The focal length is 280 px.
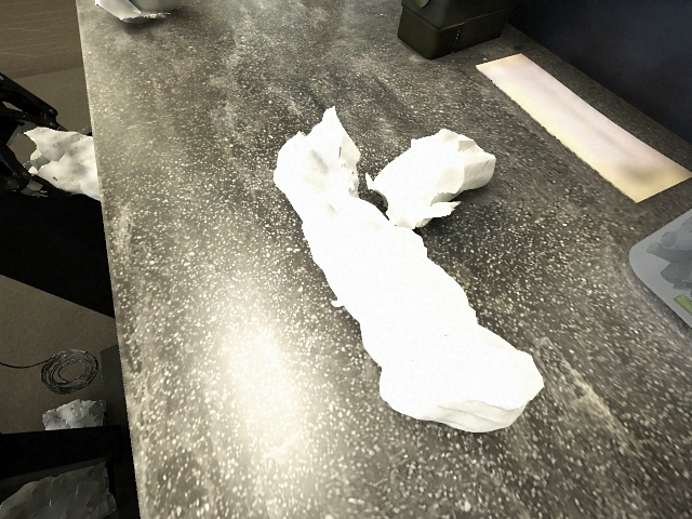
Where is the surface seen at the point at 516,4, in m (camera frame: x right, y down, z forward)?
(0.272, -0.406, 0.441)

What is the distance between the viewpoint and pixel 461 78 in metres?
0.381

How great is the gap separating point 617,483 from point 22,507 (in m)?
1.297

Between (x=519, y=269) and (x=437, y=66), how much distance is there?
1.052 feet

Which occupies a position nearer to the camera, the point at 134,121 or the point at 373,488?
the point at 373,488

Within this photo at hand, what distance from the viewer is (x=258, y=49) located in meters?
0.397

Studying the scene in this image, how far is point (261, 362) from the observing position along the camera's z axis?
20.1cm

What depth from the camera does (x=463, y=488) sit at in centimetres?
17.2

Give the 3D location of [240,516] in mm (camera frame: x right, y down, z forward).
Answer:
(-62, 150, 162)

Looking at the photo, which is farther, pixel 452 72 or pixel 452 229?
pixel 452 72

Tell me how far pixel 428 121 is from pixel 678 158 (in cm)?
29.0

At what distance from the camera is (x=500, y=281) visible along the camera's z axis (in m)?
0.239

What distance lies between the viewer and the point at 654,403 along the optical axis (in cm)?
19.8

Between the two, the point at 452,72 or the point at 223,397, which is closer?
the point at 223,397

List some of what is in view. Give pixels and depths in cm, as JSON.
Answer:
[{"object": "flat strip", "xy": [515, 71], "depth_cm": 38.9}, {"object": "long white crumpled paper", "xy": [475, 360], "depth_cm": 13.9}]

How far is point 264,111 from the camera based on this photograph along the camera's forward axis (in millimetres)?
333

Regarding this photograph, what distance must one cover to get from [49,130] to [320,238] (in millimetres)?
399

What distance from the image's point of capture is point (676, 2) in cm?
30.3
